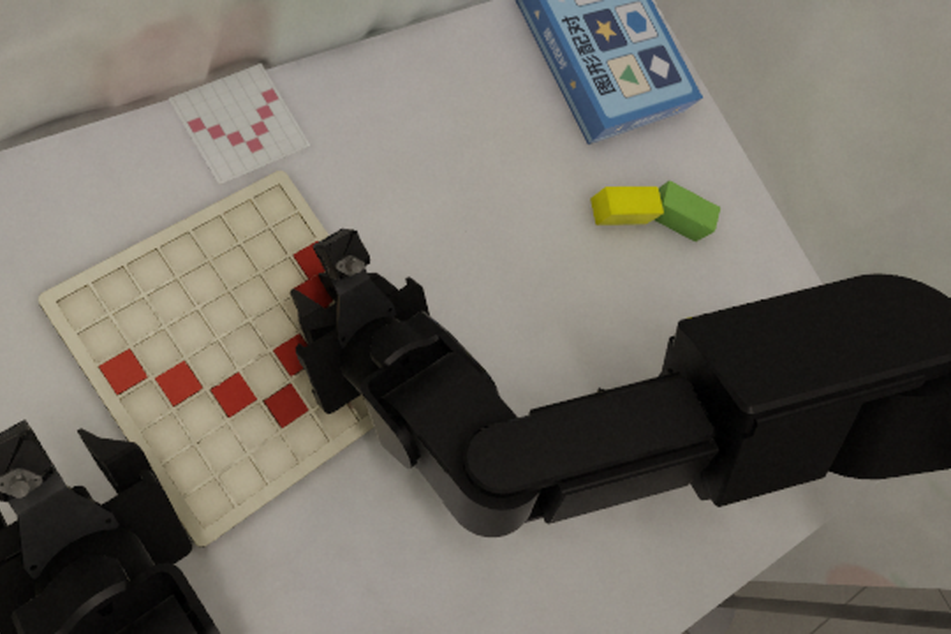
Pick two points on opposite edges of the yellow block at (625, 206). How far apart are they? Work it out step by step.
Real size ≈ 6.6 cm
Edges: (591, 206), (661, 206)
Size in pixels = 661 - 591 = 70 px
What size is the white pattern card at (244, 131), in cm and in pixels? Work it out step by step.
Real size ≈ 8.7 cm
Edges: (215, 81), (264, 165)
Size in pixels = sqrt((264 - 215)^2 + (165 - 81)^2) = 97 px
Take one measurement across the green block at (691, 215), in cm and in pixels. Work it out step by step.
Real size ≈ 6.2 cm
Edges: (660, 199), (715, 228)
Size in pixels = sqrt((715 - 660)^2 + (228 - 199)^2) = 62 px
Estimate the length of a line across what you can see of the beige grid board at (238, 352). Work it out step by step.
Real size ≈ 22.4 cm
Edges: (159, 232), (314, 469)
Size in pixels = sqrt((314 - 159)^2 + (469 - 232)^2) = 283 px
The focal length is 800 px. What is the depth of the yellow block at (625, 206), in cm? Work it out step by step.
Depth = focal length * real size / size in pixels = 800 * 6.6 / 70 = 75.4 cm
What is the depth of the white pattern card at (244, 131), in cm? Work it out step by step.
Depth = focal length * real size / size in pixels = 800 * 8.7 / 97 = 71.8 cm
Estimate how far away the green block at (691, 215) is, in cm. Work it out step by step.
Depth = focal length * real size / size in pixels = 800 * 6.2 / 62 = 80.0 cm
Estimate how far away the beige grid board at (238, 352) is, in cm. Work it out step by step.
Depth = focal length * real size / size in pixels = 800 * 22.4 / 283 = 63.3 cm
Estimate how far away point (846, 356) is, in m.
0.47
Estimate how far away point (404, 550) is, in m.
0.64
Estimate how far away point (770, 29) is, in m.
0.92
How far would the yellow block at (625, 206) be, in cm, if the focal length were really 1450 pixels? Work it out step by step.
Depth = focal length * real size / size in pixels = 1450 * 6.6 / 70 = 136.7 cm
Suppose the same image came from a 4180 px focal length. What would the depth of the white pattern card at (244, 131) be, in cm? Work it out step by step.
Depth = focal length * real size / size in pixels = 4180 * 8.7 / 97 = 374.9 cm
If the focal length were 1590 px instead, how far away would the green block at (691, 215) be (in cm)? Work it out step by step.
Depth = focal length * real size / size in pixels = 1590 * 6.2 / 62 = 159.0 cm
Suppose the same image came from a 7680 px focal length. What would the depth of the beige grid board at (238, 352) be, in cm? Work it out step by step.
Depth = focal length * real size / size in pixels = 7680 * 22.4 / 283 = 607.9 cm
